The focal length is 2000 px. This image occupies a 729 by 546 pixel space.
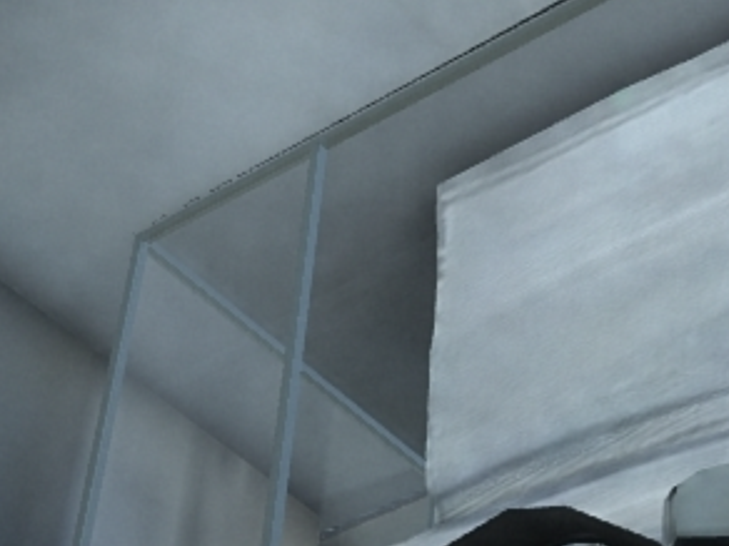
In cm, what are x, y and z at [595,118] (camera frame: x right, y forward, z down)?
(4.6, 40.1, -3.1)

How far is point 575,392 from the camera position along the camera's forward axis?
35.7cm

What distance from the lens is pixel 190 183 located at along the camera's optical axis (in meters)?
0.435

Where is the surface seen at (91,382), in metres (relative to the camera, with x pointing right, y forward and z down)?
(-0.063, 0.472, 0.025)

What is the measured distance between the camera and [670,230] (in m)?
0.366

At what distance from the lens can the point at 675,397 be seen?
343mm

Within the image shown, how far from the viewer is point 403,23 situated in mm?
397

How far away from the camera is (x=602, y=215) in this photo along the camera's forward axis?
383 millimetres

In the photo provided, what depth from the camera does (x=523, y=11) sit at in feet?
1.288

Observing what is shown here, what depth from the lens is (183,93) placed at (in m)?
0.416

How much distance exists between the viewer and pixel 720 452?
31.0 cm
